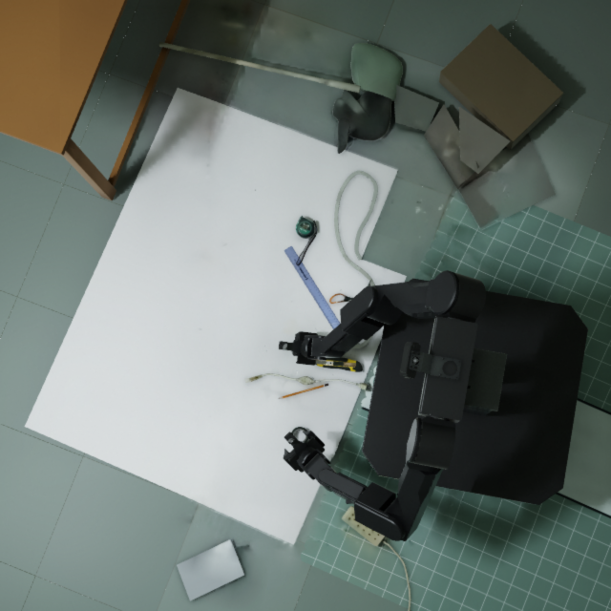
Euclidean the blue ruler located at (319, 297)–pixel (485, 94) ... 0.84 m.
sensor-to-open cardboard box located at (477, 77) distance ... 4.09 m.
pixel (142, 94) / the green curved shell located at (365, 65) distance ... 0.75 m.
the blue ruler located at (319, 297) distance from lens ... 4.12 m.
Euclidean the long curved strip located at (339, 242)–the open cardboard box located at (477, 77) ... 0.69 m.
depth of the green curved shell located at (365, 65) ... 4.15 m.
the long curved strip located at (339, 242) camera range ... 4.14 m.
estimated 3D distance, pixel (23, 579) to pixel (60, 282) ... 0.97 m.
